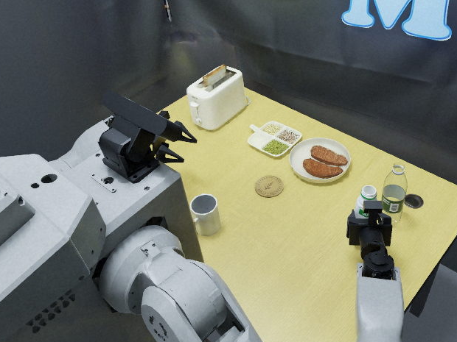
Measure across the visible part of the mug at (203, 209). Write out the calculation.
Real size ≈ 13.1 cm
Edge pixels: (201, 194), (209, 236)
Apparent size = √((209 - 201)² + (236 - 194)²) = 43 px
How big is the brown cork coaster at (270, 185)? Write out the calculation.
Real size ≈ 9.5 cm
Edge pixels: (255, 186), (283, 186)
Apparent size = 283 - 255 = 28 px
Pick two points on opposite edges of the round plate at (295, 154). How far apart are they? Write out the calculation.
Real size ≈ 20.8 cm
Edge pixels: (289, 160), (349, 160)
Apparent size = 349 - 289 = 60 px
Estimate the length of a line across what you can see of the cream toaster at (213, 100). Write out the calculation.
Real size ≈ 23.5 cm
Edge pixels: (190, 110), (244, 88)
Apparent size = √((244 - 190)² + (110 - 88)²) = 58 px
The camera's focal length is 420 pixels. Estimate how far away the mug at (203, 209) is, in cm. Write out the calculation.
Distance from the camera = focal length × real size / apparent size = 420 × 13.1 / 43 = 128.0 cm
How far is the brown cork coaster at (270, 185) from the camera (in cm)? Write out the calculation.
Distance from the camera = focal length × real size / apparent size = 420 × 9.5 / 28 = 142.5 cm
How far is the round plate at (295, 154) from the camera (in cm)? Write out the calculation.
Distance from the camera = focal length × real size / apparent size = 420 × 20.8 / 60 = 145.6 cm
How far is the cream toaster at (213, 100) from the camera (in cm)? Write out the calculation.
Distance from the camera = focal length × real size / apparent size = 420 × 23.5 / 58 = 170.2 cm
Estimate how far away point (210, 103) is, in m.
1.580
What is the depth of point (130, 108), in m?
0.735
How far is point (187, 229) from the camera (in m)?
0.832
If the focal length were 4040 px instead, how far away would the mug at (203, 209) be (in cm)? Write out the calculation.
Distance from the camera = focal length × real size / apparent size = 4040 × 13.1 / 43 = 1230.8 cm
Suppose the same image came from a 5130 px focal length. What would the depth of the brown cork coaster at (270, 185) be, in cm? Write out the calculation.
Distance from the camera = focal length × real size / apparent size = 5130 × 9.5 / 28 = 1740.5 cm
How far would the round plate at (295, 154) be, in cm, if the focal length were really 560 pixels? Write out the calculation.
Distance from the camera = focal length × real size / apparent size = 560 × 20.8 / 60 = 194.1 cm
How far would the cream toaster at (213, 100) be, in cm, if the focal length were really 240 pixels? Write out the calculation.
Distance from the camera = focal length × real size / apparent size = 240 × 23.5 / 58 = 97.2 cm
